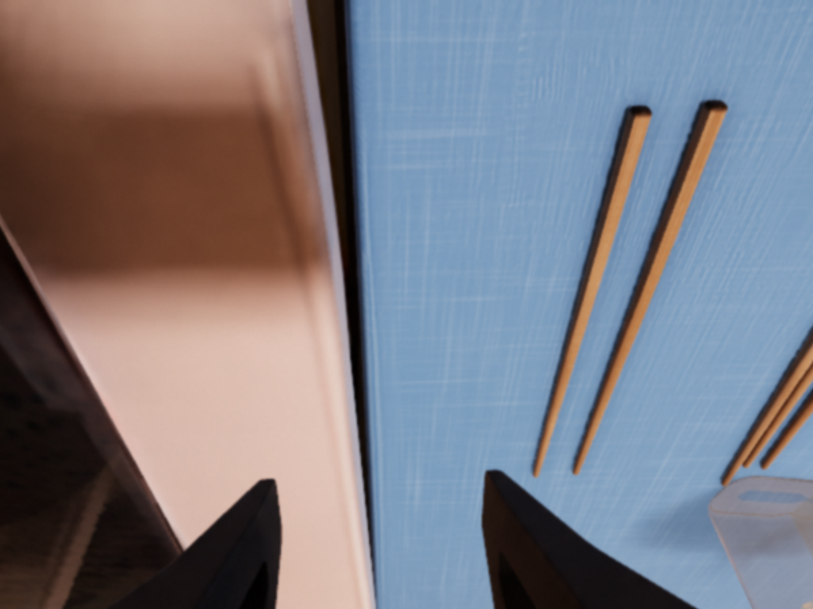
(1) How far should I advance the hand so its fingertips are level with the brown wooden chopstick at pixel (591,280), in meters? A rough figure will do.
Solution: 0.15
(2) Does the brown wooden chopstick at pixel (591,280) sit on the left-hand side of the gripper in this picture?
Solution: No.
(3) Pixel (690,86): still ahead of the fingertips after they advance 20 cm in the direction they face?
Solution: No.
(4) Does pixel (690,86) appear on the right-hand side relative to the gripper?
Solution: Yes.
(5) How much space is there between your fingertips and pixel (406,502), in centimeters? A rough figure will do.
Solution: 28
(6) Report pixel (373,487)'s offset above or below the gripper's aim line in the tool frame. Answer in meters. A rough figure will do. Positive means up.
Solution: -0.17
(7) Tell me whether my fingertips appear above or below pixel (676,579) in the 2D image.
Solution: Above.
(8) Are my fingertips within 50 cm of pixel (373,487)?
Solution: Yes.
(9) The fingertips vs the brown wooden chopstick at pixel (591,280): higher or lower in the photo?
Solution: Lower.
